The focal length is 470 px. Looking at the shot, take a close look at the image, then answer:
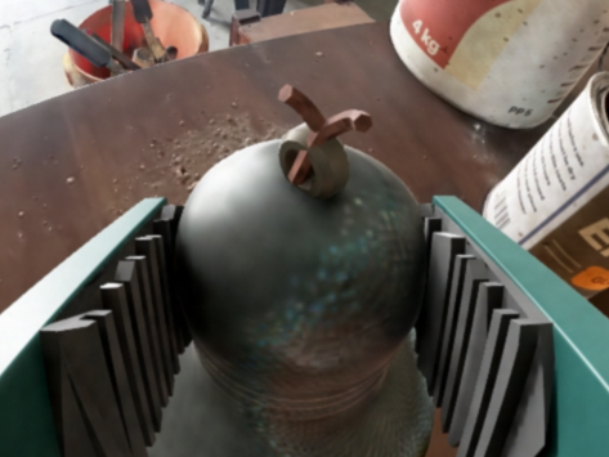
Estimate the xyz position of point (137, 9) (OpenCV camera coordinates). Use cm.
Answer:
(-32.7, -43.7, 82.4)

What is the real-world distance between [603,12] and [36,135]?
0.40 metres

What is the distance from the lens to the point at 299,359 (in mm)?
61

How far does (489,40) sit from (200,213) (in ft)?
1.03

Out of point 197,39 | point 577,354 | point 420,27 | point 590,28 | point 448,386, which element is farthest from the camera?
point 197,39

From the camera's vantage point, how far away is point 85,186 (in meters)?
0.27

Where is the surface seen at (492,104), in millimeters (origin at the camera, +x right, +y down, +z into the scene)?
(151, -101, 351)

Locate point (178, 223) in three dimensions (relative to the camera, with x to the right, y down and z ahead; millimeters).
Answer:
(-20, -1, 73)

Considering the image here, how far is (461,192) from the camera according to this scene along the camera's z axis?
1.070 feet

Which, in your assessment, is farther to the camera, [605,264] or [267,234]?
[605,264]

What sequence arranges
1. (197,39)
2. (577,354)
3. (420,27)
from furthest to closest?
(197,39)
(420,27)
(577,354)

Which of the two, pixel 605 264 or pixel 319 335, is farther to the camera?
pixel 605 264

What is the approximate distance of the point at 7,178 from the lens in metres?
0.26

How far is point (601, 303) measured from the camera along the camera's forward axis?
0.31 m

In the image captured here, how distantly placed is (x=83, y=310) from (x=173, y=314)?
0.03m

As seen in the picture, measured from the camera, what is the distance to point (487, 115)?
361 mm

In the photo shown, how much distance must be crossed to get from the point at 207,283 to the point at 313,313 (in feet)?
0.05

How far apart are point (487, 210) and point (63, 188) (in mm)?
285

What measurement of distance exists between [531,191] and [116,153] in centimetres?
26.1

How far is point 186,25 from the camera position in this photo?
3.432 feet

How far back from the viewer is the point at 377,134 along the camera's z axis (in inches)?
13.23

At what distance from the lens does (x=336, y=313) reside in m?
0.06

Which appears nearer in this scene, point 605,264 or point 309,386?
point 309,386
